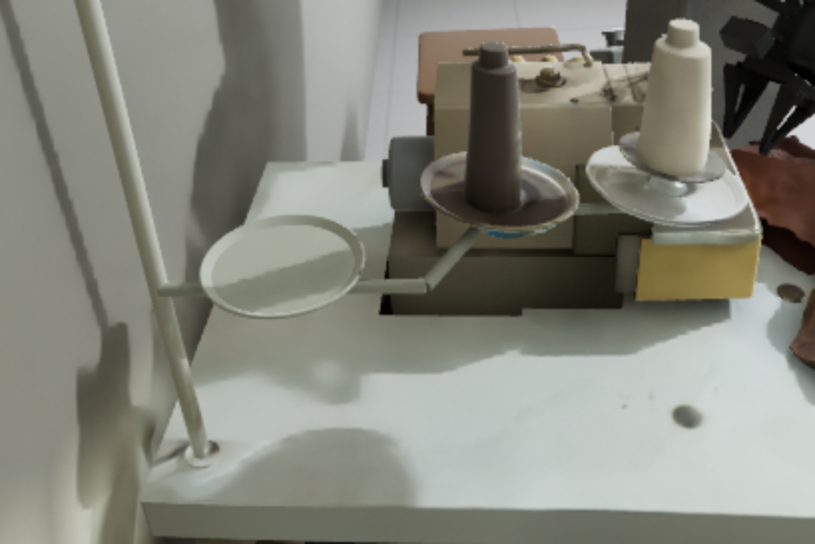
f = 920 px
longest side of the dark thread cone seen at column 493, row 130:
12.1cm.
length estimate for the white thread cone seen at column 668, row 96:
10.8cm.
the dark thread cone seen at column 493, row 130 physical width:
3.5cm.
direct distance the dark thread cone seen at column 493, row 130–the thread stand seen at column 305, row 272:
16.2cm.
the white thread cone seen at column 668, row 96 breadth:
4.3cm.
